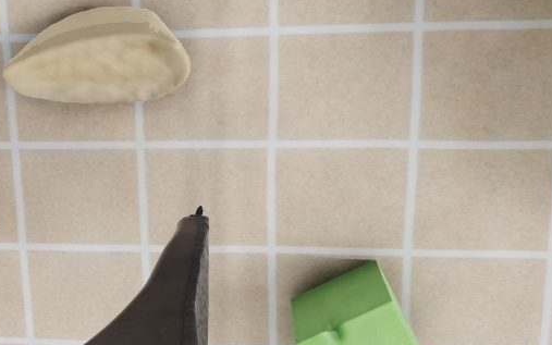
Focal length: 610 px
From the camera's viewpoint, the closer of the beige dumpling at pixel (97, 56) and the spot at pixel (392, 206) is the beige dumpling at pixel (97, 56).
A straight line from the spot at pixel (277, 62) to the beige dumpling at pixel (97, 56) would be 61 mm long.
Relative to the camera, the spot at pixel (277, 62) sits at a depth of 209 mm.
The scene depth at the spot at pixel (437, 153) is 216 mm.
The spot at pixel (280, 281) is at a depth of 229 mm.
The distance from the camera to the spot at pixel (185, 199) is 220 mm.
From the viewpoint of this photo, the spot at pixel (491, 298) is 231 mm away.
